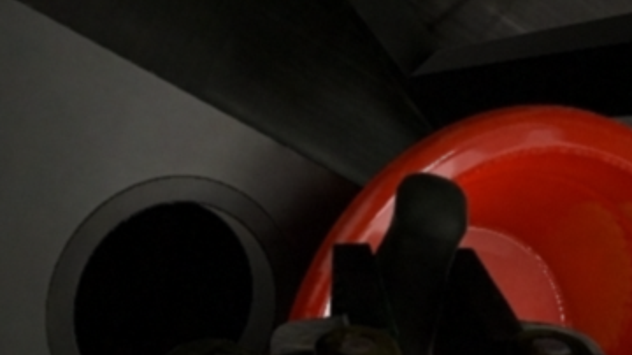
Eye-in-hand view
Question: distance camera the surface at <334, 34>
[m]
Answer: It's roughly 1.098 metres from the lens.

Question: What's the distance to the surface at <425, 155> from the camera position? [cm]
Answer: 26.7 centimetres from the camera.

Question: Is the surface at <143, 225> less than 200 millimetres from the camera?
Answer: no

